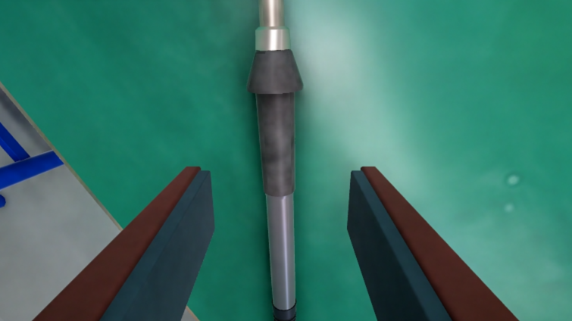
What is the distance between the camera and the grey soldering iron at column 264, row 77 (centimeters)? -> 11.4 centimeters
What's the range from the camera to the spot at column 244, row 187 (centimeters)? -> 14.7 centimeters
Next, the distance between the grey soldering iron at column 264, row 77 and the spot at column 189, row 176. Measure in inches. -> 1.8 inches
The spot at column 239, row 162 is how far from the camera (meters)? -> 0.143 meters
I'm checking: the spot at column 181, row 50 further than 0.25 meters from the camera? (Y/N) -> N
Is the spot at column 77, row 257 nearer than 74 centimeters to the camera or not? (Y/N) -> N
